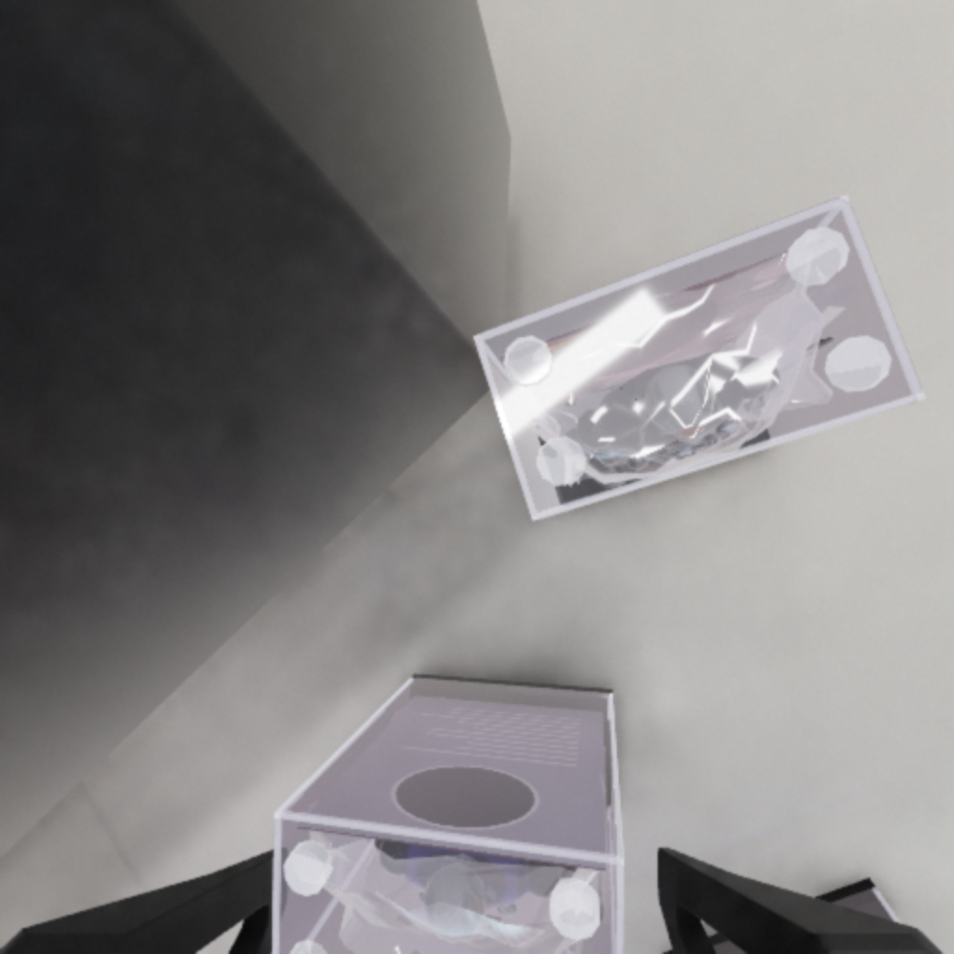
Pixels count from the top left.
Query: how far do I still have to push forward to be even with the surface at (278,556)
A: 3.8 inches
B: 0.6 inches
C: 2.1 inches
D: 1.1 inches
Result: D
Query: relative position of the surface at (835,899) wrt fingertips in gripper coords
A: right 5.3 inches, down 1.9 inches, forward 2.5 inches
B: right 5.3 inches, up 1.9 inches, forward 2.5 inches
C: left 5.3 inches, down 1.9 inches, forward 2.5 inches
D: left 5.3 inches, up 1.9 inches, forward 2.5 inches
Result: A
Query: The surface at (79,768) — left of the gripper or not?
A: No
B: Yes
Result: B
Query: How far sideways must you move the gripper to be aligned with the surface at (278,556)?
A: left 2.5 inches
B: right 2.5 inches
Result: A
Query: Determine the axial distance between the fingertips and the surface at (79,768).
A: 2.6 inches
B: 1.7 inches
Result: A
